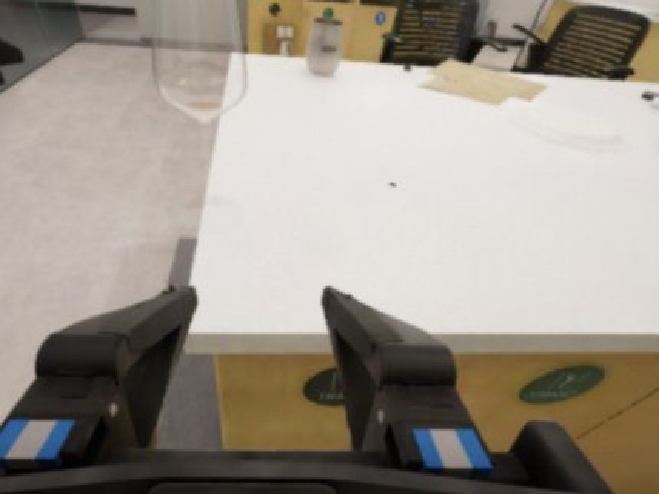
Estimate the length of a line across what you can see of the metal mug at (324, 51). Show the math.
True size ≈ 13.4 cm
Endpoints: (324, 18), (324, 76)
Apparent size = 76 − 18 = 58 px
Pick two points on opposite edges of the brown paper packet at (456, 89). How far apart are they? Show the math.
True size ≈ 20.2 cm
Endpoints: (422, 83), (506, 98)
Apparent size = √((506 − 422)² + (98 − 83)²) = 85 px
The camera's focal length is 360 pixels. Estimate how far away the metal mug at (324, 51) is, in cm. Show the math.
Distance = focal length × true size / apparent size = 360 × 13.4 / 58 = 83.2 cm
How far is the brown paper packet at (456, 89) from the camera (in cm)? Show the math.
Distance = focal length × true size / apparent size = 360 × 20.2 / 85 = 85.6 cm
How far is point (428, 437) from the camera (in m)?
0.074
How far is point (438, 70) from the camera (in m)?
1.022
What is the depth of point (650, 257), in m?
0.448
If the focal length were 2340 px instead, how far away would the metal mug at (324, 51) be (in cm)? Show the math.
Distance = focal length × true size / apparent size = 2340 × 13.4 / 58 = 540.6 cm
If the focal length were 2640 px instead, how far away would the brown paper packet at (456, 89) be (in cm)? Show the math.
Distance = focal length × true size / apparent size = 2640 × 20.2 / 85 = 627.4 cm
